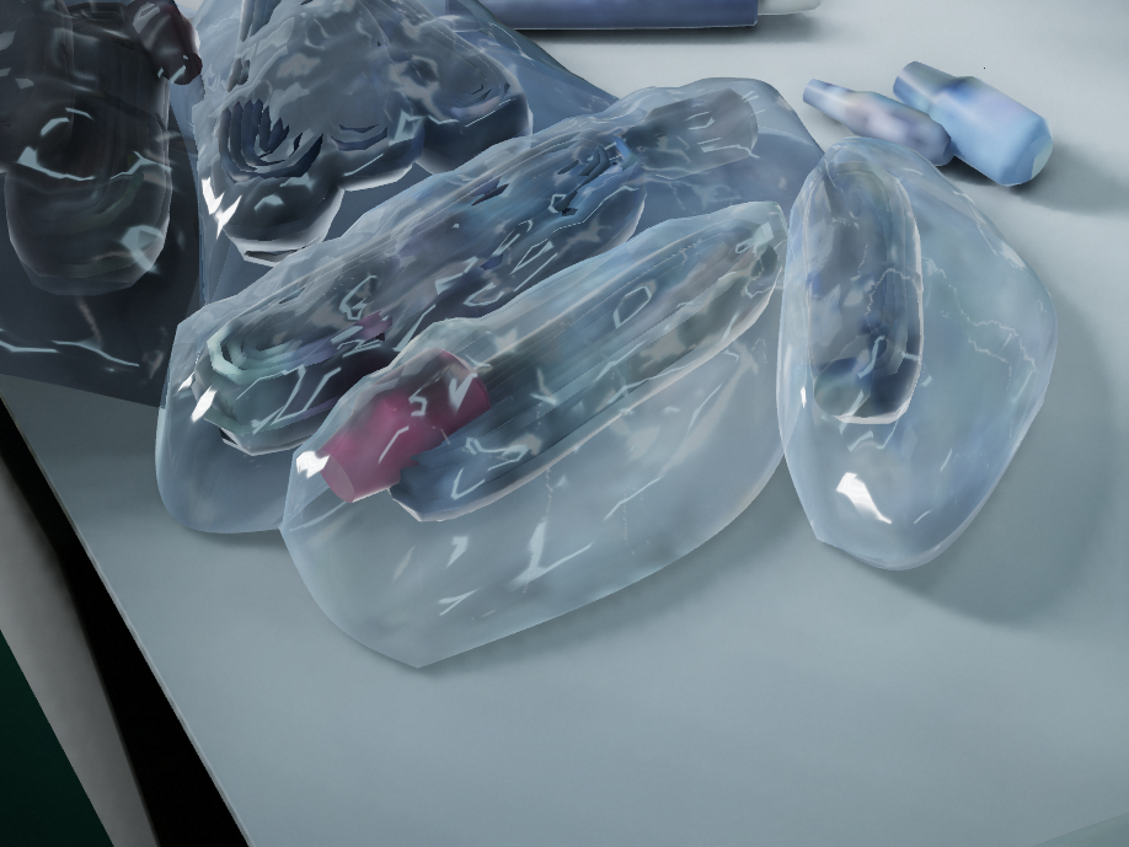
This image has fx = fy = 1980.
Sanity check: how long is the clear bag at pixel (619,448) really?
About 0.144 m.

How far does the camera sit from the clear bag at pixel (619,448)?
It's roughly 0.509 m from the lens.

